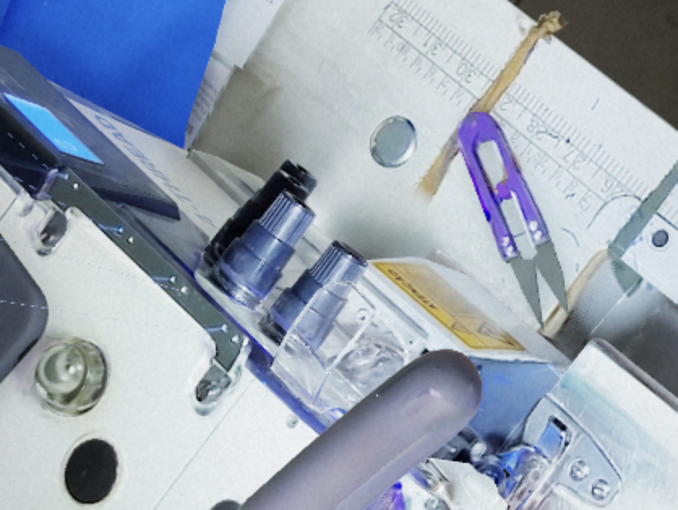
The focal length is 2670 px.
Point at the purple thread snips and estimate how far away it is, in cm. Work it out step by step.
Pixel: (489, 130)
Edges: (490, 227), (538, 207)
Apparent size = sqrt((538 - 490)^2 + (227 - 207)^2) = 52 px
Actual size: about 2.4 cm
Depth = focal length * actual size / apparent size = 2670 * 2.4 / 52 = 123.2 cm
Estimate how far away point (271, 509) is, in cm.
78.3
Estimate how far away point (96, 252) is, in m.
1.020
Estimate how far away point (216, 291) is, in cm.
101.7
